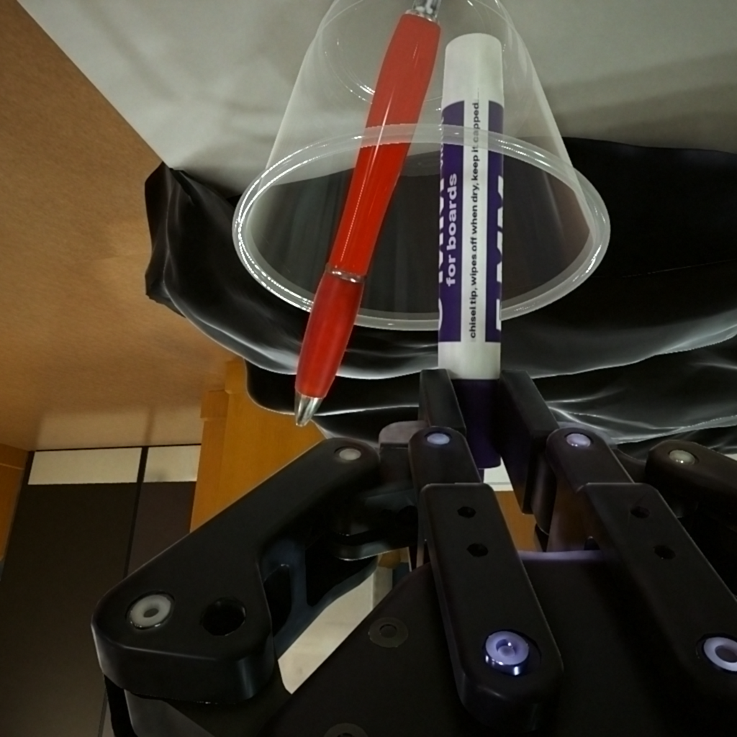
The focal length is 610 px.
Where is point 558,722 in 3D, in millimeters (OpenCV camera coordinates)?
(22, 40, 69)

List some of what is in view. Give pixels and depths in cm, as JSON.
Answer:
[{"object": "red pen", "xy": [340, 320], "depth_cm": 18.7}]

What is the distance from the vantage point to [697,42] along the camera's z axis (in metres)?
0.187

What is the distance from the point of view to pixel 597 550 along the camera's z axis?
0.102 metres

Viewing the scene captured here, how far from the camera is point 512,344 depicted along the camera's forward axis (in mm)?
240

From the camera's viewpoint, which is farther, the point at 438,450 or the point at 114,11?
the point at 114,11

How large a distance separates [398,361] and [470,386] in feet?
0.262

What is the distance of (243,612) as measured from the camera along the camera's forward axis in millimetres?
82

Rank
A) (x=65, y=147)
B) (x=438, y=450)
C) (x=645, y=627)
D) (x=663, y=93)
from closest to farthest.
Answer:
(x=645, y=627) → (x=438, y=450) → (x=663, y=93) → (x=65, y=147)

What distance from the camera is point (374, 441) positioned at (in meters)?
0.497

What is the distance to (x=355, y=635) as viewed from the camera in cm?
8.2

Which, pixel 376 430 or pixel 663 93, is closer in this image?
pixel 663 93

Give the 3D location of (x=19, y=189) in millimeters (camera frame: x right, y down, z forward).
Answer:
(-880, -451, 1540)

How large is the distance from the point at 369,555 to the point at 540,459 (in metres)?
0.042

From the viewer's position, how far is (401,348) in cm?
23.0

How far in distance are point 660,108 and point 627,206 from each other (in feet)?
0.123

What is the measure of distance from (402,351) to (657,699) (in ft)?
0.549

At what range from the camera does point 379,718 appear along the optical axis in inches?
2.76
